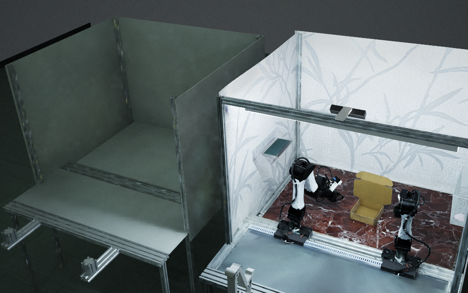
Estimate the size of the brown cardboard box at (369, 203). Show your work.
Actual size ≈ 29.3 cm
Opposite edges: (364, 222), (377, 174)
Size in pixels = sqrt((377 - 364)^2 + (222 - 174)^2) = 50 px
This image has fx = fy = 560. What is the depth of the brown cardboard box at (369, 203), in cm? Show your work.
Depth = focal length * actual size / size in pixels = 560 * 29.3 / 50 = 328.2 cm
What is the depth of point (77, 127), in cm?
405.1
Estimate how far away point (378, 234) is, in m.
3.18
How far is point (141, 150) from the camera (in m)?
4.13
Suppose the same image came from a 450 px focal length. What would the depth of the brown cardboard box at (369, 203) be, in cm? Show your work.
Depth = focal length * actual size / size in pixels = 450 * 29.3 / 50 = 263.7 cm
